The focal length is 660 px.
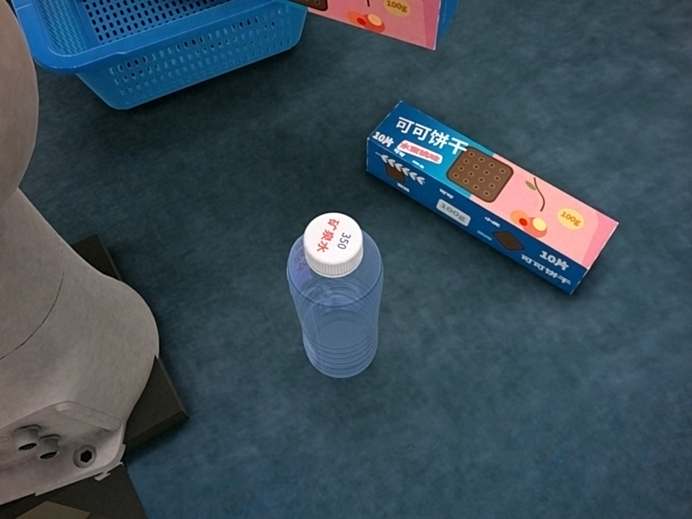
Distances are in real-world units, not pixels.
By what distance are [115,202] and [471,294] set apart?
1.053ft

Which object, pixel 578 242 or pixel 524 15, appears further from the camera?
pixel 524 15

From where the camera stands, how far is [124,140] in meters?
0.618

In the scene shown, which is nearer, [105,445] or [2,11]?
[2,11]

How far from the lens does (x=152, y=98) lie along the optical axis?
0.627 meters

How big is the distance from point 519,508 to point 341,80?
1.355 feet

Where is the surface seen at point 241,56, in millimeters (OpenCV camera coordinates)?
(-99, -193, 628)

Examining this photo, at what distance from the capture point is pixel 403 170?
1.825ft

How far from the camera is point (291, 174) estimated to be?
1.961ft

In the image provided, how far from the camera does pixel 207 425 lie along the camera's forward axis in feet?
1.638

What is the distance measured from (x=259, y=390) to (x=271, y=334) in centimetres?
4.6

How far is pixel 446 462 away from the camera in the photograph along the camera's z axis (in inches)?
19.05

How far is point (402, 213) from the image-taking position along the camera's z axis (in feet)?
1.895

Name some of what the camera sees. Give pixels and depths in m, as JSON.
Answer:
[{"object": "blue basket", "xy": [77, 45], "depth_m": 0.624}, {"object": "biscuit box", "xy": [542, 214], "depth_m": 0.518}]

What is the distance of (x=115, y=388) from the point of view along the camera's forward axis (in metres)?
0.453

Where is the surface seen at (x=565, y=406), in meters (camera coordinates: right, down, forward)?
(0.166, 0.111, 0.500)

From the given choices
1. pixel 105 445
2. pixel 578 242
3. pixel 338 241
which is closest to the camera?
pixel 338 241

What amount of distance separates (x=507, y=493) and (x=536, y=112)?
0.347m
